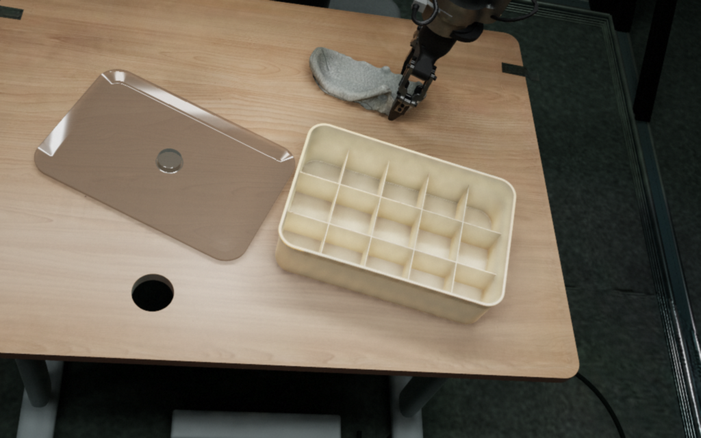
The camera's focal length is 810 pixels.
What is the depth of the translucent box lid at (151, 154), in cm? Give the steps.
Real span ≈ 29.8 cm
Edge pixels: (67, 112), (268, 212)
Span in pixels = √((268 − 67)² + (212 − 112)²) = 225 px
Depth = focal length × real span ÷ span in pixels = 810 × 29.8 ÷ 225 = 107.3 cm
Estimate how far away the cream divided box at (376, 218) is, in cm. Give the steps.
Real span ≈ 30.0 cm
Edge pixels: (289, 191), (508, 259)
Span in pixels = √((508 − 289)² + (259 − 191)²) = 229 px
Depth = focal length × real span ÷ span in pixels = 810 × 30.0 ÷ 229 = 106.1 cm
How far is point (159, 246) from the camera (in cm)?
101.0
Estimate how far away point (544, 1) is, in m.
2.306
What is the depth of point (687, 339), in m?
1.819
